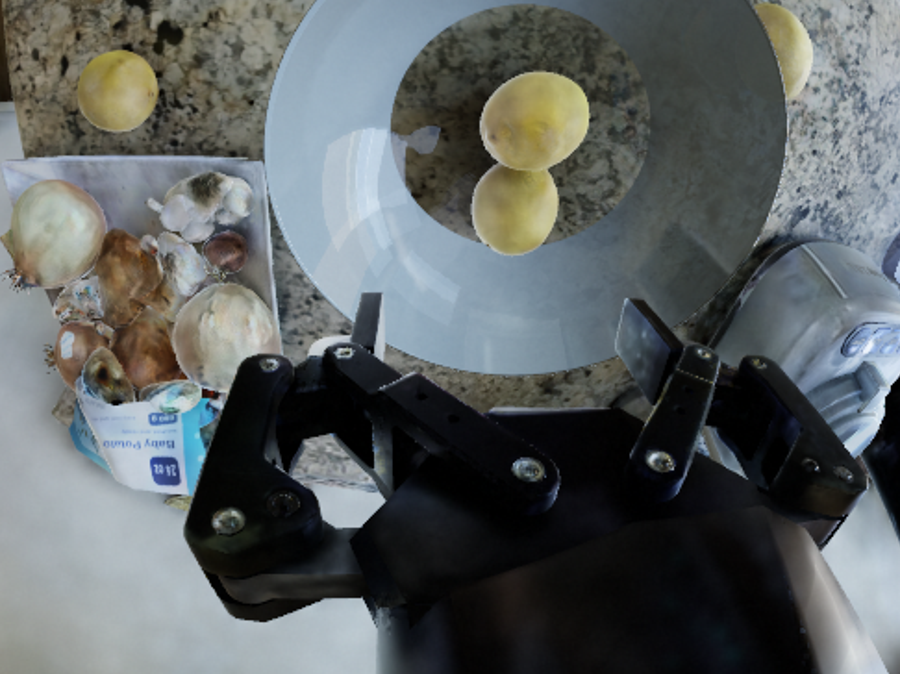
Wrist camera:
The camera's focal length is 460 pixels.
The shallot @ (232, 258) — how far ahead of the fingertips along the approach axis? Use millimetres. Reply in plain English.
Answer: Counting only the direction the gripper points, the shallot @ (232, 258) is ahead of the jaw tips by 159 mm.
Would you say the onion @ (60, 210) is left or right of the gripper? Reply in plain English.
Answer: The lateral correction needed for the onion @ (60, 210) is to the left.
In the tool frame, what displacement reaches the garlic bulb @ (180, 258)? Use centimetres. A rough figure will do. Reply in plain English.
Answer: The fingertips will meet the garlic bulb @ (180, 258) after a gripper-frame move of 22 cm left, 3 cm down and 16 cm forward.
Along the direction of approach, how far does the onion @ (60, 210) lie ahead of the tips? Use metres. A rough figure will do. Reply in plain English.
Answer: Projected onto the approach axis, the distance from the fingertips to the onion @ (60, 210) comes to 0.12 m.
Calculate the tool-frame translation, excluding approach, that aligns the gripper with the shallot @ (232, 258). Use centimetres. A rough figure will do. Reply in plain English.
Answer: The alignment correction needed for the shallot @ (232, 258) in gripper coordinates is 17 cm left and 4 cm down.
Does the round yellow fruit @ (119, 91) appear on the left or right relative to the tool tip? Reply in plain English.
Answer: From the hand's current position, the round yellow fruit @ (119, 91) is to the left.
